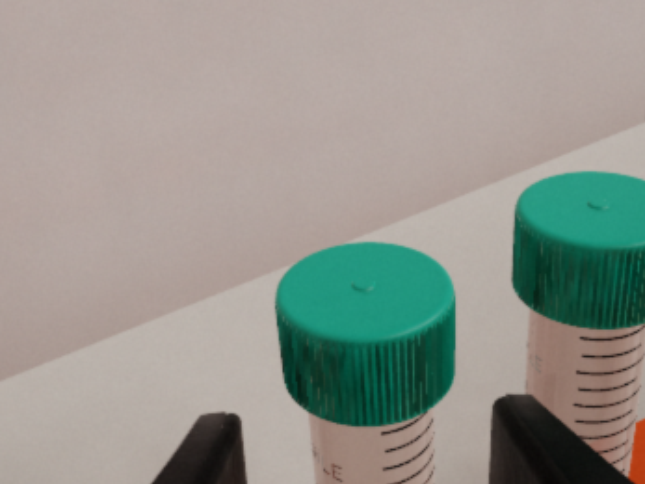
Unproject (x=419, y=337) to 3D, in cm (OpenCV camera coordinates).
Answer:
(1.1, 1.1, 10.0)

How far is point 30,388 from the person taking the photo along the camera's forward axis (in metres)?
0.29

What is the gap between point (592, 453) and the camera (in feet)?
0.33

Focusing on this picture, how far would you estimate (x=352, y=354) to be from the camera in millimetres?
99

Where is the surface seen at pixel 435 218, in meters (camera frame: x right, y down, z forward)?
(0.047, -0.010, 0.365)

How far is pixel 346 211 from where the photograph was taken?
37.8cm

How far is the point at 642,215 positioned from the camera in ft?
0.38

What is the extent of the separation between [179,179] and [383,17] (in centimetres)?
10.4

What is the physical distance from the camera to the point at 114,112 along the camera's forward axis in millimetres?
305

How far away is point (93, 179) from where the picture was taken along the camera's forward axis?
0.31 metres

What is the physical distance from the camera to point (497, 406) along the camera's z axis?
116mm

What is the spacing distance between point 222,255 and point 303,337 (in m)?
0.26

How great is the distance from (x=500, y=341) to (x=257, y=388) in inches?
3.22

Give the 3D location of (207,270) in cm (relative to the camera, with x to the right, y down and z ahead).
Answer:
(-4.7, 1.2, 35.3)

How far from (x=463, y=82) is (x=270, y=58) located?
0.323 feet

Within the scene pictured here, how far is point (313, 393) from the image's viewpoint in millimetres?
105
